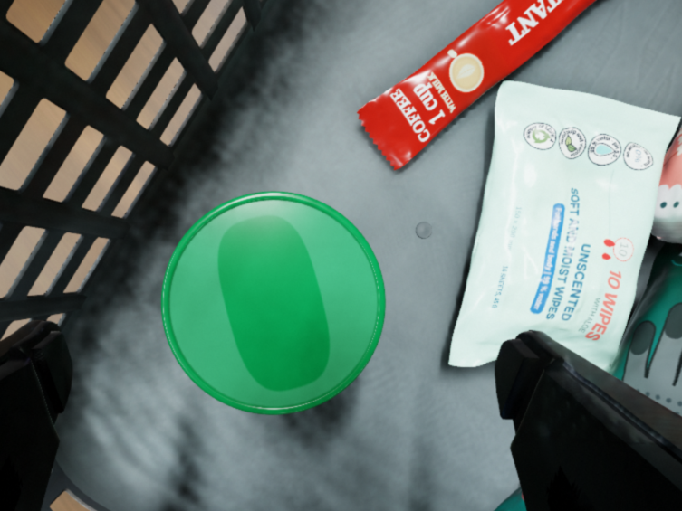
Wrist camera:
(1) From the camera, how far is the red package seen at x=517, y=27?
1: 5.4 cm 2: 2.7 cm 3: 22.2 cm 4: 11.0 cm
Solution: 3
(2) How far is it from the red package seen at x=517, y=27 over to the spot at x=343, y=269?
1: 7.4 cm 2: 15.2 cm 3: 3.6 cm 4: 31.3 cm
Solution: 2
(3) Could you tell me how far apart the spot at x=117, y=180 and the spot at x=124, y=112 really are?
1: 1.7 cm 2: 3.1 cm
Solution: 2
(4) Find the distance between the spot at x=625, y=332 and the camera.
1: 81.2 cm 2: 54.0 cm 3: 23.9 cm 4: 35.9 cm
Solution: 3
